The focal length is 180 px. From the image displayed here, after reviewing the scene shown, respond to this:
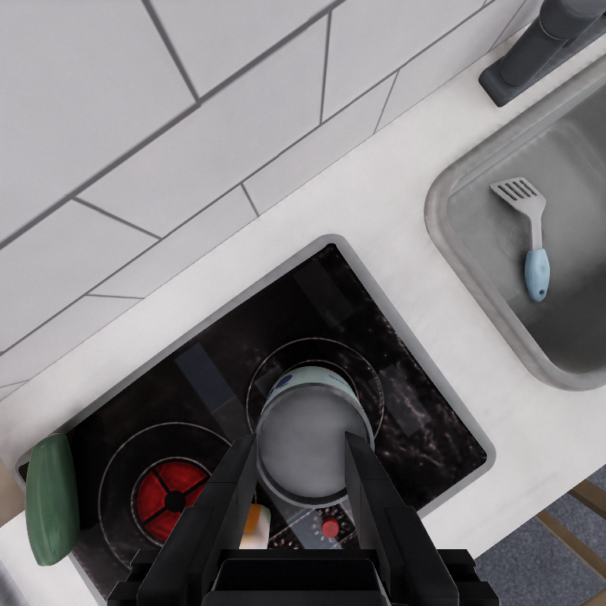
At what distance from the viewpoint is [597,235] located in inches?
7.31

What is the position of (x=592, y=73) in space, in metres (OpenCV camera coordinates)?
(0.196, -0.155, 0.125)

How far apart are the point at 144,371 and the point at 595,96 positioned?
0.439m

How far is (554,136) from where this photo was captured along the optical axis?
0.616ft

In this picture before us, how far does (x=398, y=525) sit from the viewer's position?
0.181 ft

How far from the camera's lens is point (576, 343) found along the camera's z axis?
0.143 meters

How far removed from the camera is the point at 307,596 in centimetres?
2.7

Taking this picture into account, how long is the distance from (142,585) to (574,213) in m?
0.378

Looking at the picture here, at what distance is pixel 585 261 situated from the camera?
0.609 feet

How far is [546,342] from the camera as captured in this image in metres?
0.158

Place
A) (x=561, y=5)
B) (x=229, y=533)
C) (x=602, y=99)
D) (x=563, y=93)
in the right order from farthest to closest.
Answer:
(x=602, y=99) > (x=563, y=93) > (x=561, y=5) > (x=229, y=533)

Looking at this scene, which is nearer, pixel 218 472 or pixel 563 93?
pixel 218 472

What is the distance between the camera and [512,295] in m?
0.186

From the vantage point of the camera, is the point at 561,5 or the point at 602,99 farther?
the point at 602,99

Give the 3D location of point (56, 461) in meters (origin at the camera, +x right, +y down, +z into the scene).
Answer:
(-0.153, 0.098, 0.114)

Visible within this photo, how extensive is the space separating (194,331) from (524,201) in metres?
0.308

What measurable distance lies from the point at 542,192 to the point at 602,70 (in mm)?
87
